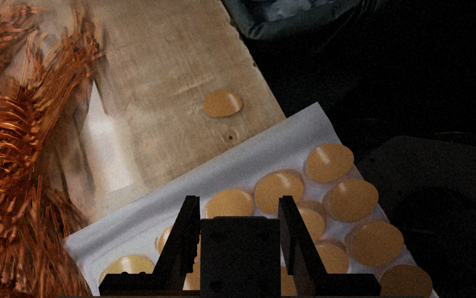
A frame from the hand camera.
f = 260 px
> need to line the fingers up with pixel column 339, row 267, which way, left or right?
From what I can see, right.
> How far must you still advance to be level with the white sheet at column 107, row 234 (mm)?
That'd be 41 mm.
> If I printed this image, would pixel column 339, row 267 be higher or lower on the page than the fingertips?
Pixel column 339, row 267 is lower in the image.
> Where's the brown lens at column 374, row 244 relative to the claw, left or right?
Right, judging by the image.
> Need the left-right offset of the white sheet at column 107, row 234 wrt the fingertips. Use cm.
Approximately 12.4 cm left.
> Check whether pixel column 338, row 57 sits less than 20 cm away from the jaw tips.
no
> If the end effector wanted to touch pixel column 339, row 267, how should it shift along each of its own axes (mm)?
It's 92 mm right, 72 mm down and 25 mm forward in the gripper's frame.
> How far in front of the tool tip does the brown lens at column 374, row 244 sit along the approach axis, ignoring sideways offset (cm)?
It's 3.4 cm.
